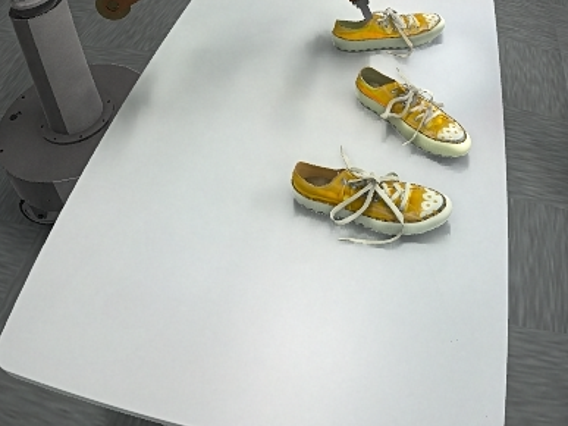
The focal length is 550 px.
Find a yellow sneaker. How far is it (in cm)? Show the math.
Location: (317, 179)
Edge pixels: (292, 184), (354, 195)
Size in pixels = √((354 − 292)² + (195 − 184)²) = 63 px
Actual size ≈ 9.6 cm
Distance from the camera = focal length × actual size ÷ size in pixels = 550 × 9.6 ÷ 63 = 83.8 cm
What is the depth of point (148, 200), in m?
0.850
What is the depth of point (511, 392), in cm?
145.9
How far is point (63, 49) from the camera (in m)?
1.310
